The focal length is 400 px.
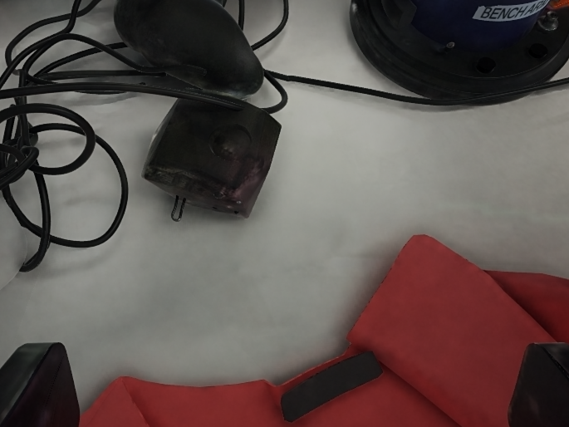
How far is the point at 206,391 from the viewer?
198 millimetres

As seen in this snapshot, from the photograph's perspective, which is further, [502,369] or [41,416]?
[502,369]

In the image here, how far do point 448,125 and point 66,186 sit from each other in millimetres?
253

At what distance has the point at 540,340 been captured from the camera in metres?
0.20

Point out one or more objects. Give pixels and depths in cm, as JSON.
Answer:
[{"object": "small black box", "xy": [207, 162], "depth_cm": 19.5}]

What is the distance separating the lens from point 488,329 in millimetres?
200

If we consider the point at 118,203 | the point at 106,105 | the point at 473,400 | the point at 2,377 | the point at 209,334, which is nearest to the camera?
the point at 2,377

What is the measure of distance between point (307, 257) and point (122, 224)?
11.3 centimetres

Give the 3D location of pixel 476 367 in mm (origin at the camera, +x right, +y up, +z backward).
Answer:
(90, -72, -194)

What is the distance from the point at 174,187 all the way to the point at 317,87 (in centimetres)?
13.6

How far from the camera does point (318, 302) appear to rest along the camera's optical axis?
22.1 centimetres

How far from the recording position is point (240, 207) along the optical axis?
21.8cm

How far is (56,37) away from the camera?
0.849ft

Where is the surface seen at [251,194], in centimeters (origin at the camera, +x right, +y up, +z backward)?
(-1.8, 1.0, -21.5)

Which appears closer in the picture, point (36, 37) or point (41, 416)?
point (41, 416)

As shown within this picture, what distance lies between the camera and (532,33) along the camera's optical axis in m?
0.28

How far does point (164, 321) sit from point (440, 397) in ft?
0.47

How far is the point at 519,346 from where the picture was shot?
0.20 m
